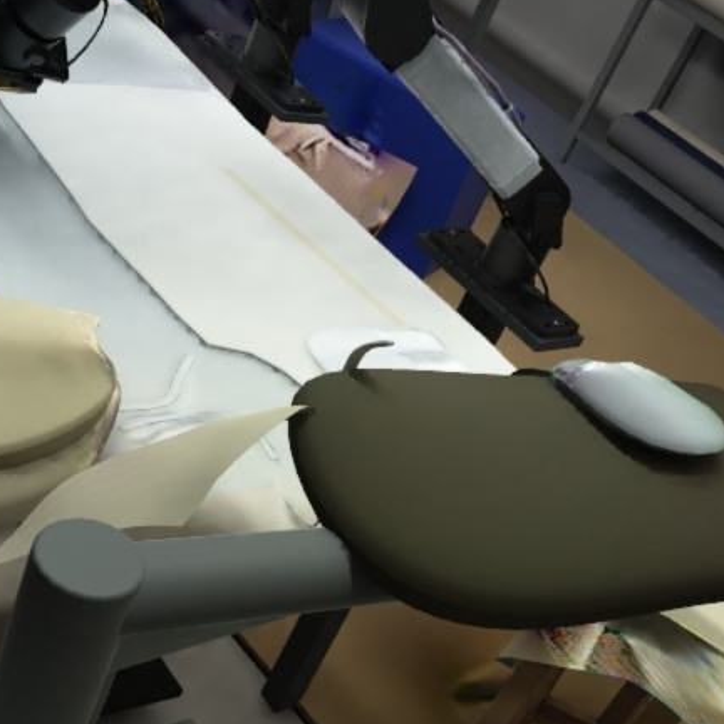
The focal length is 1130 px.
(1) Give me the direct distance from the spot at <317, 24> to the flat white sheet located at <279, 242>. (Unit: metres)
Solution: 1.89 m.
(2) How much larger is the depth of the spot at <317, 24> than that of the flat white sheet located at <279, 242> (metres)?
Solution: 1.75 m.
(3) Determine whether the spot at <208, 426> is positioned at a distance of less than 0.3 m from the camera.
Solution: No.
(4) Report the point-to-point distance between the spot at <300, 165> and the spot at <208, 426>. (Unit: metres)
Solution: 2.28 m.
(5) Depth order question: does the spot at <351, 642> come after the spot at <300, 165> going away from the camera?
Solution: No.
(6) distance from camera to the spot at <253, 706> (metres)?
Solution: 1.60 m.
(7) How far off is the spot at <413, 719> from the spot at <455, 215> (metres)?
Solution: 1.52 m.
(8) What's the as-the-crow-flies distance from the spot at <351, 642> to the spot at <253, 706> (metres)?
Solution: 0.22 m.
